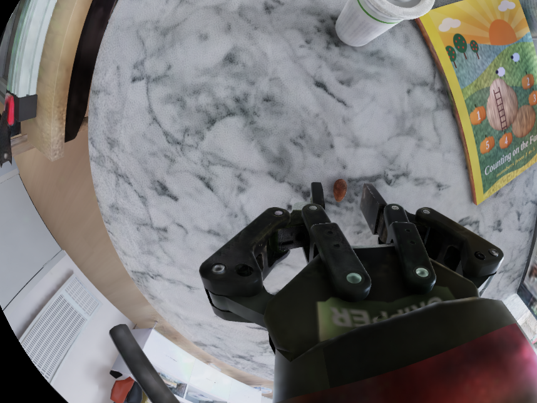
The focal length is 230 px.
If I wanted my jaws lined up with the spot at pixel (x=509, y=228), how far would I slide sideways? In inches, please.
Right: 9.9 inches
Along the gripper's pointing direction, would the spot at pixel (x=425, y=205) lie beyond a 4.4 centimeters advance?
No
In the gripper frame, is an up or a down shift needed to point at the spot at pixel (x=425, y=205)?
Down
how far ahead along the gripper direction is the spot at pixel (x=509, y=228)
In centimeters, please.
Roughly 2.1 centimeters
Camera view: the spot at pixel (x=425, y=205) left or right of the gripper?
Right
